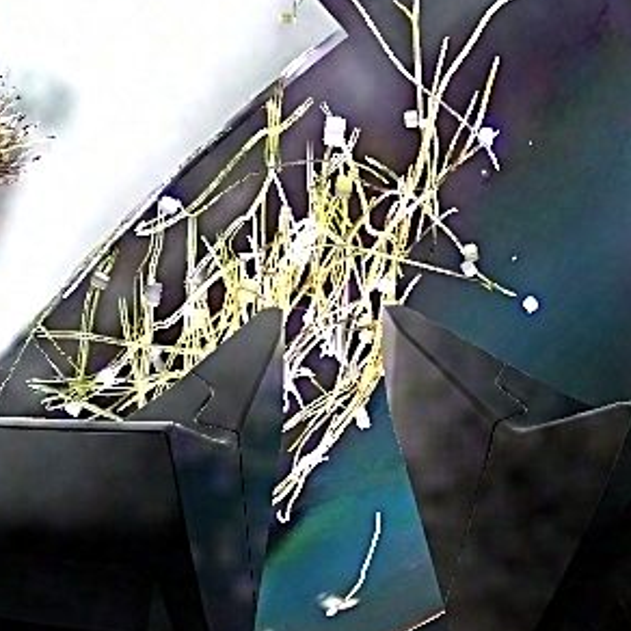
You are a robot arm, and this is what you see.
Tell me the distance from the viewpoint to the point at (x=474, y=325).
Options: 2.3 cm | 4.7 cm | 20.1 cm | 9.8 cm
20.1 cm
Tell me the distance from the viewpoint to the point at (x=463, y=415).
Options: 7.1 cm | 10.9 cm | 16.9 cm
7.1 cm
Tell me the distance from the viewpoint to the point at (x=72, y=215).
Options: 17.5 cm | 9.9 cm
17.5 cm
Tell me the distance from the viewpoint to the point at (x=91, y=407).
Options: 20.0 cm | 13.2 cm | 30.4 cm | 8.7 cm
20.0 cm
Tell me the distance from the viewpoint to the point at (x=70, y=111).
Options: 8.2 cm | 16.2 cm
16.2 cm
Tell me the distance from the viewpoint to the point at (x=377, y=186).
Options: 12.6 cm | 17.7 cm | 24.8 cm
17.7 cm
